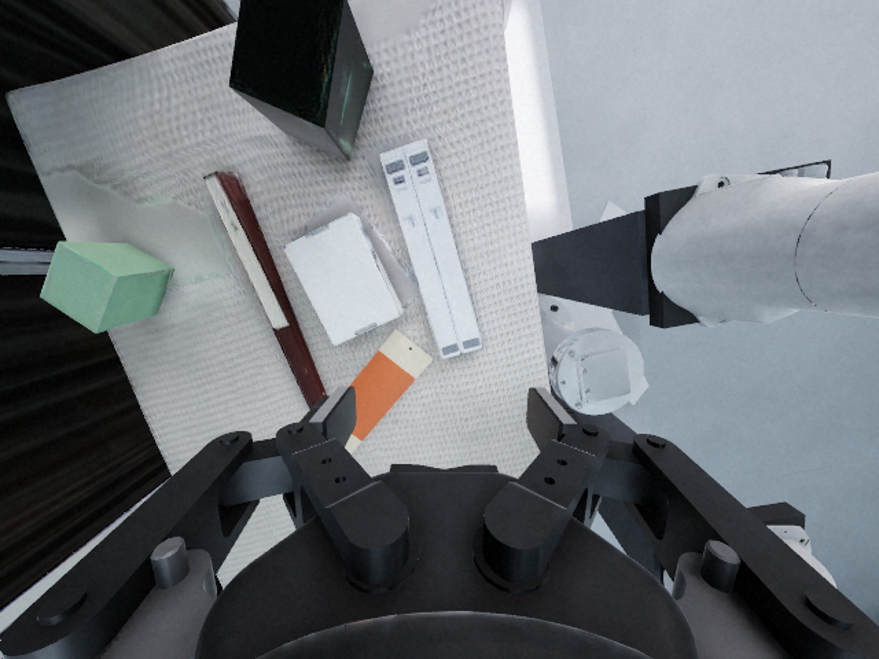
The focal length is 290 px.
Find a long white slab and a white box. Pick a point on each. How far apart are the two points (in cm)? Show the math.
Long white slab: at (422, 231), depth ≈ 36.9 cm
White box: at (339, 301), depth ≈ 36.0 cm
Difference across the image ≈ 13.4 cm
Depth difference = 36.9 − 36.0 = 0.9 cm
Distance = √(difference across the image² + depth difference²) = √(13.4² + 0.9²) = 13.4 cm
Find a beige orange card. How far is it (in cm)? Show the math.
Position in the image: (378, 378)
Edge pixels: (357, 376), (392, 406)
Size in the image = √((392 − 357)² + (406 − 376)²) = 46 px
True size ≈ 6.7 cm
Distance = focal length × true size ÷ size in the image = 290 × 6.7 ÷ 46 = 42.2 cm
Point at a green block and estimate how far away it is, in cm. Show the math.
Position in the image: (128, 295)
Edge pixels: (87, 327), (121, 243)
Size in the image = √((121 − 87)² + (327 − 243)²) = 91 px
True size ≈ 11.4 cm
Distance = focal length × true size ÷ size in the image = 290 × 11.4 ÷ 91 = 36.3 cm
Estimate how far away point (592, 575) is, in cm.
5.4
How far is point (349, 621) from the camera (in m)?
0.047
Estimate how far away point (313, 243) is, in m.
0.347
